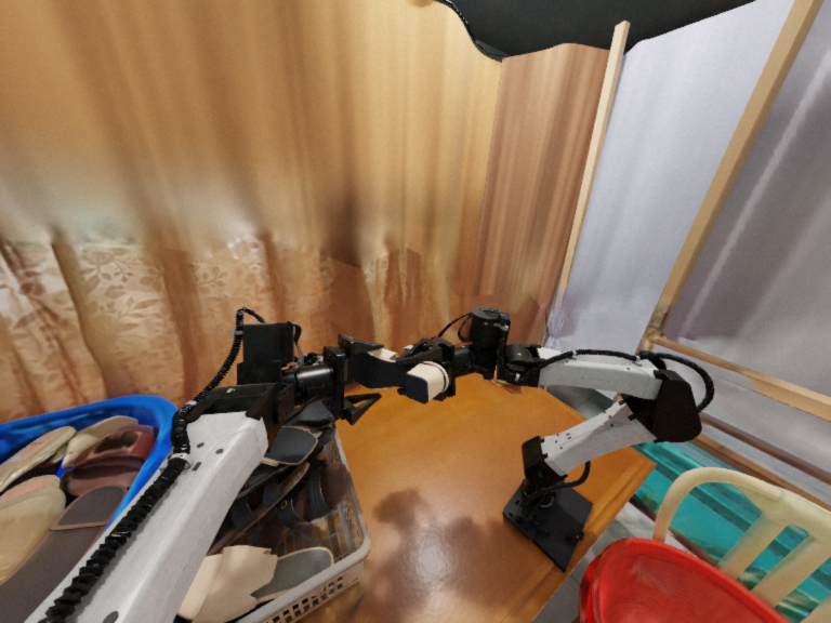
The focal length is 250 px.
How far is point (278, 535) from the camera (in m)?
0.482
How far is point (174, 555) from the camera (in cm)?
14.8
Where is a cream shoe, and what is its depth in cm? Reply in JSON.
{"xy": [39, 450], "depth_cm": 45.1}
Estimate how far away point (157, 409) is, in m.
0.539
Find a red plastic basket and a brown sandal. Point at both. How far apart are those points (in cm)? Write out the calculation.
Red plastic basket: at (606, 590), depth ≈ 62.1 cm
Brown sandal: at (317, 502), depth ≈ 46.3 cm
Gap in the image plane ≈ 74.8 cm
Depth gap = 62.1 - 46.3 = 15.8 cm
Straight-line distance = sqrt(gap in the image plane^2 + depth gap^2) = sqrt(74.8^2 + 15.8^2) = 76.5 cm
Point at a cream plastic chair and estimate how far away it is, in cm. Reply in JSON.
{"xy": [807, 558], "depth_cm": 51.1}
